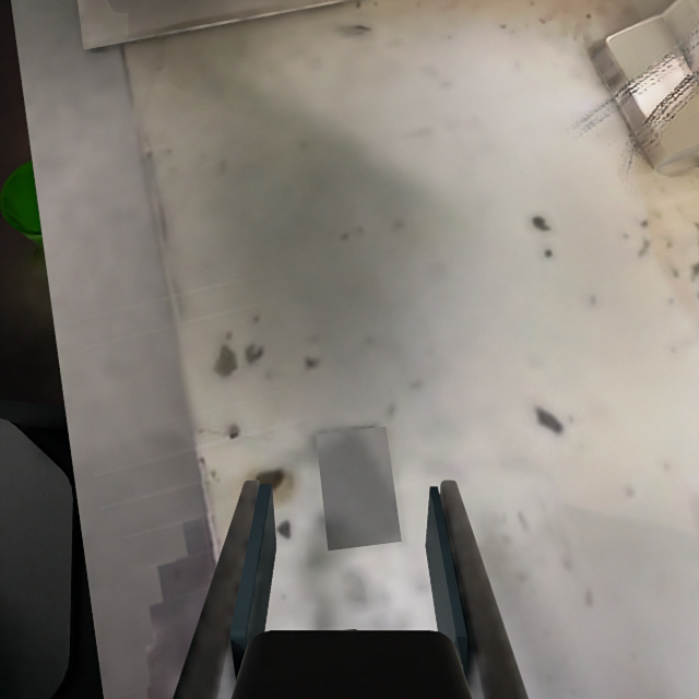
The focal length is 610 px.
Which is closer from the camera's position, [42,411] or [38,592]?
[42,411]

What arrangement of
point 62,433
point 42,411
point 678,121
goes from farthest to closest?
point 62,433 → point 42,411 → point 678,121

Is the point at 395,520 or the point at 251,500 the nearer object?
the point at 251,500

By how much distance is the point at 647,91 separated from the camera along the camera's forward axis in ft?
0.677

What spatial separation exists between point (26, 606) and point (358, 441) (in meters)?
0.861

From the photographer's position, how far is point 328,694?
0.057 meters

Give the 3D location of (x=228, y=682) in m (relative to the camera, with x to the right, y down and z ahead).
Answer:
(-0.022, 0.061, 0.111)

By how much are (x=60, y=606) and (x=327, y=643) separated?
926 millimetres

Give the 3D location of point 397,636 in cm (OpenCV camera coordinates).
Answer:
(0.5, 3.2, 6.7)

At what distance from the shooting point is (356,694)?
0.057m

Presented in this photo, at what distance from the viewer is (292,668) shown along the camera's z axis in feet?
0.200

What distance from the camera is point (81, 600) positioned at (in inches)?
33.84

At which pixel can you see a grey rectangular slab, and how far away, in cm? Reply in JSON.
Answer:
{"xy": [355, 458], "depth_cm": 17.8}

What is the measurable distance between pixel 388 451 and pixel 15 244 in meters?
0.718

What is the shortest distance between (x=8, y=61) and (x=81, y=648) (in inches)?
31.75

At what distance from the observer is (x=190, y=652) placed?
108 mm

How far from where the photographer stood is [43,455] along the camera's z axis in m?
0.895

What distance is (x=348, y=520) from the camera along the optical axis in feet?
0.569
